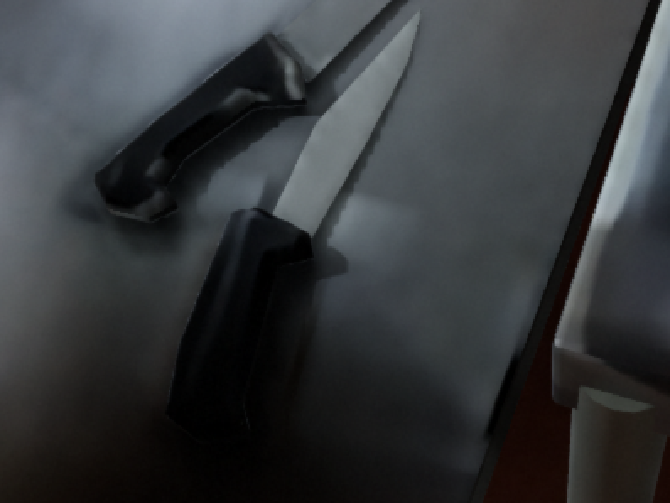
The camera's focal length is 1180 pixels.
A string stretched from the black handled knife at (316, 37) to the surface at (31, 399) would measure 11.1 in.
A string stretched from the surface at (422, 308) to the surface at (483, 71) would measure 6.4 in.
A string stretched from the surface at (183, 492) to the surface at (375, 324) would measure 5.3 in.
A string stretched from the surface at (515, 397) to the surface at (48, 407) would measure 9.9 in.
